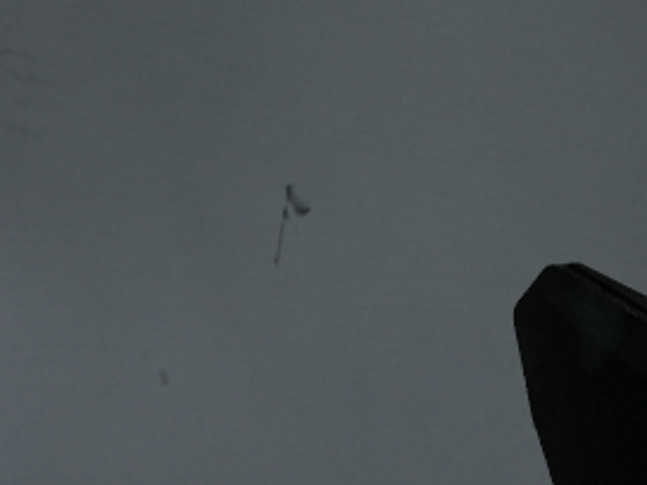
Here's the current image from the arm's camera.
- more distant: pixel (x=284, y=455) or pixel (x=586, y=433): Pixel (x=284, y=455)
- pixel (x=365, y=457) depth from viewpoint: 349 mm
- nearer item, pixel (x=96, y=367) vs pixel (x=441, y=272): Pixel (x=96, y=367)
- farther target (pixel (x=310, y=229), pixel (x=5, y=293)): Pixel (x=310, y=229)
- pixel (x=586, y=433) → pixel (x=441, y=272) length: 249 mm
